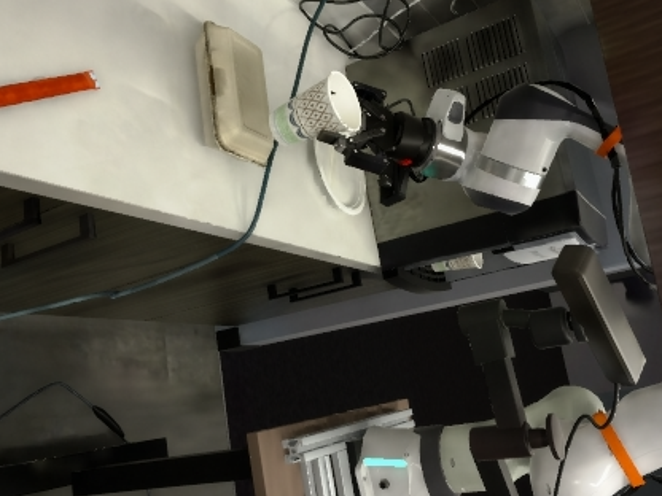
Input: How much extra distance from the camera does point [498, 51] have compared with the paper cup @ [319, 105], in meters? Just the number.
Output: 0.59
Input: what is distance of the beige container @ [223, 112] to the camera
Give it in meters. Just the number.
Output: 1.10
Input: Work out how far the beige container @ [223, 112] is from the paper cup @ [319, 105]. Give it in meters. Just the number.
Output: 0.21
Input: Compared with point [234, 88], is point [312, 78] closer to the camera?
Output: no
